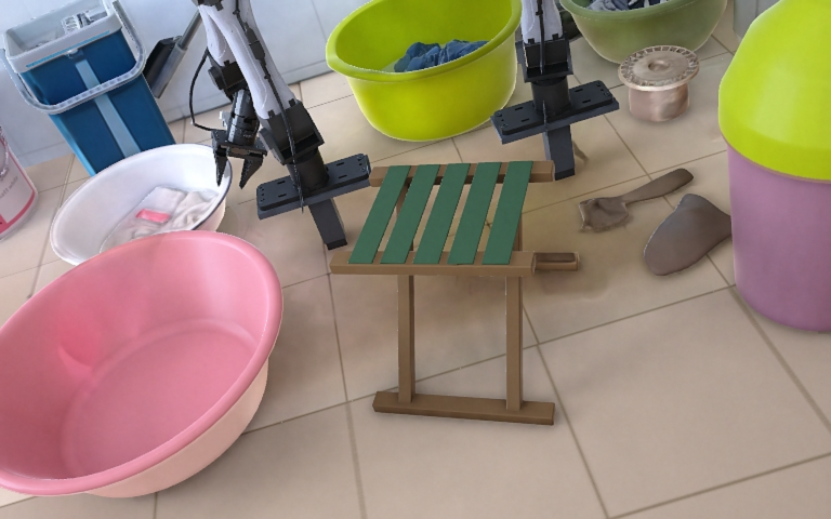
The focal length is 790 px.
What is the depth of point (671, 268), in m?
1.229
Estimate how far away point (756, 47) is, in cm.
91.3
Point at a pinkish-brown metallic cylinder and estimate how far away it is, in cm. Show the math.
Position in the image: (664, 94)
Endpoints: (628, 93), (698, 70)
Size in the image = sqrt((698 - 628)^2 + (93 - 70)^2) = 74 px
Physical size ≈ 13.5 cm
Depth = focal length * physical size / size in the image = 790 * 13.5 / 74 = 144.1 cm
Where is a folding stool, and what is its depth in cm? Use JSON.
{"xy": [508, 249], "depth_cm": 96.6}
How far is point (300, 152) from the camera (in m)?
1.333
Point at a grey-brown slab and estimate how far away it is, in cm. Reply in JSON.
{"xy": [672, 239], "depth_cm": 125.7}
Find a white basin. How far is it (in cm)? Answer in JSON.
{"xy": [71, 230], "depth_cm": 157.9}
